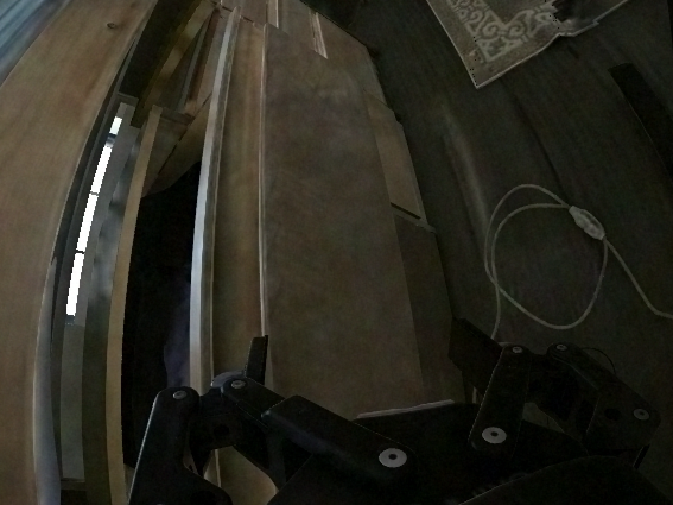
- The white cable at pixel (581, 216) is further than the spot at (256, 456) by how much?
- 518 millimeters
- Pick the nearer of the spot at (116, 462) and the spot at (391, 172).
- the spot at (116, 462)
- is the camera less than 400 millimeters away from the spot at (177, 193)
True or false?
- false
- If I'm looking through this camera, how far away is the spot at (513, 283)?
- 733 millimeters
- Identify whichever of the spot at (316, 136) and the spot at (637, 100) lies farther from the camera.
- the spot at (637, 100)
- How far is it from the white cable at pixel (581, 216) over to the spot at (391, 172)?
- 471 millimeters
